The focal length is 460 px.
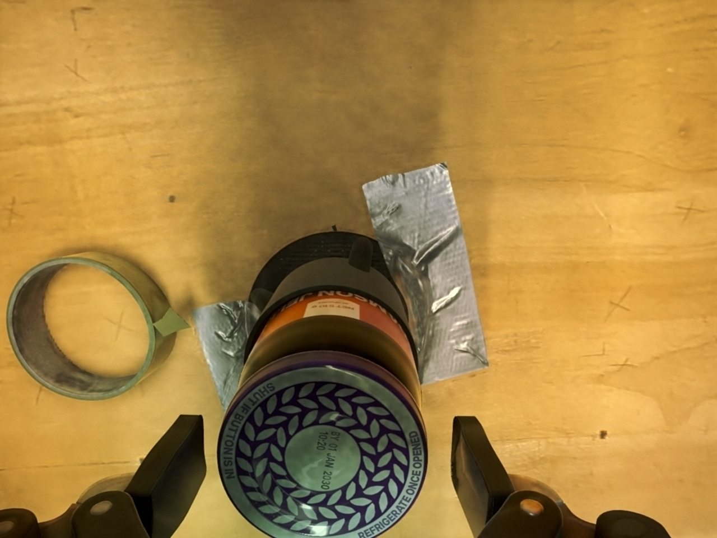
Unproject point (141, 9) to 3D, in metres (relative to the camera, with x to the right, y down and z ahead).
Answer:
(-0.112, -0.134, 0.240)

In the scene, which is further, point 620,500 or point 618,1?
point 620,500

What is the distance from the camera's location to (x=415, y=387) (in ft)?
0.543

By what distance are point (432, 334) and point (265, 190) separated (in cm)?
12.8

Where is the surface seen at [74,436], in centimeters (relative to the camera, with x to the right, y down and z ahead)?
(-17.9, 10.5, 29.1)

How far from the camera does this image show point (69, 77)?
247 mm

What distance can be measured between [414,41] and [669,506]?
33.0 centimetres

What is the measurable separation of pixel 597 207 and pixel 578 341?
0.262 feet

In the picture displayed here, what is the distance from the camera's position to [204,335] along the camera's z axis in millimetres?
277

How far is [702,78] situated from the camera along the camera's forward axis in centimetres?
24.7

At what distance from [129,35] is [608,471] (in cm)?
38.1

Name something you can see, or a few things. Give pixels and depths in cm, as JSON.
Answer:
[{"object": "tape roll", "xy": [159, 315], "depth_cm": 25.6}]

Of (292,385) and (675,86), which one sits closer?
(292,385)

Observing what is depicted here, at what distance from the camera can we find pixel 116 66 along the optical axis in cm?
24.6

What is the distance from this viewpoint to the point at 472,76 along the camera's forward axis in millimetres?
247

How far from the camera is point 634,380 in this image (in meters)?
0.283

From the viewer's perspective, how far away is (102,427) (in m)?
0.290
